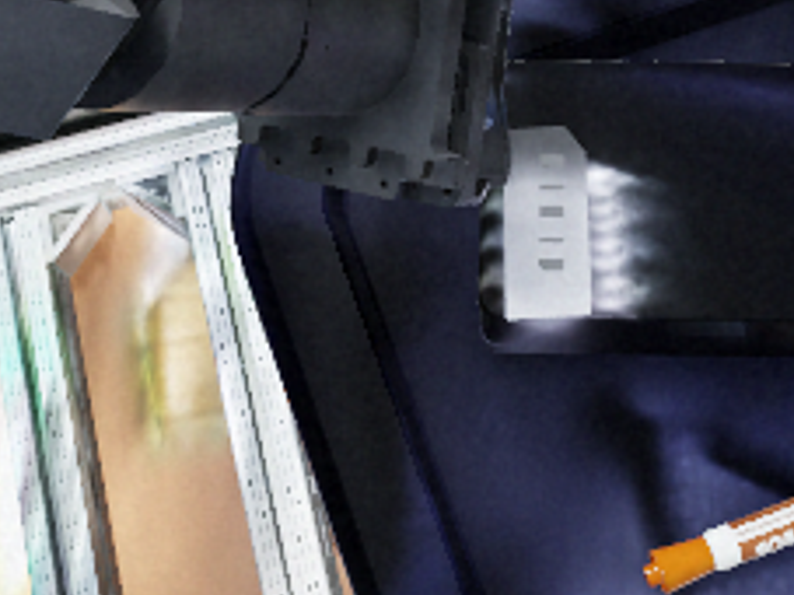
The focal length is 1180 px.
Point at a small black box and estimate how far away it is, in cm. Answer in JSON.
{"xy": [620, 187], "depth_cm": 47.9}
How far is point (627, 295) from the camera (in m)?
0.47
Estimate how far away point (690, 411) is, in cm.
51.3
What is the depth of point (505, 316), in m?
0.47
